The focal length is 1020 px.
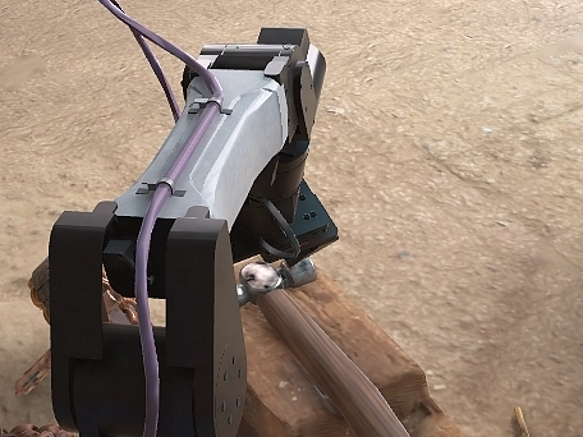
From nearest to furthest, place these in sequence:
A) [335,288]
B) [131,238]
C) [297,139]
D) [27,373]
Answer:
[131,238]
[297,139]
[335,288]
[27,373]

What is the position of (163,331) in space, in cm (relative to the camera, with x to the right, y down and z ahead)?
(-6.9, 6.1, 55.3)

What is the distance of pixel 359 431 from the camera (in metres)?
0.899

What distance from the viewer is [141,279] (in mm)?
508

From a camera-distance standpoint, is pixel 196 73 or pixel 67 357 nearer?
pixel 67 357

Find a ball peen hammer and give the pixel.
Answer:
[380, 433]

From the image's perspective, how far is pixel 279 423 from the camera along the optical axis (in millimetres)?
938

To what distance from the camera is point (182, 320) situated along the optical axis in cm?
52.0

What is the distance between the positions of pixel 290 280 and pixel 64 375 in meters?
0.556

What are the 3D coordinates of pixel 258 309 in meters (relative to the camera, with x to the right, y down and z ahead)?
(-0.034, 0.095, 1.064)

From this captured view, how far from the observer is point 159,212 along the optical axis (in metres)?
0.544

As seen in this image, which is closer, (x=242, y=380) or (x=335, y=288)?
(x=242, y=380)

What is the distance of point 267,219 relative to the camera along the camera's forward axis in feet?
2.655

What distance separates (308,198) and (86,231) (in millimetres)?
357

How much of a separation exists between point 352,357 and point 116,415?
0.479m

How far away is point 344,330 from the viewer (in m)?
1.025

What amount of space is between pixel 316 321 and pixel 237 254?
23.9 centimetres

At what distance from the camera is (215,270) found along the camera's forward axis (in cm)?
51.4
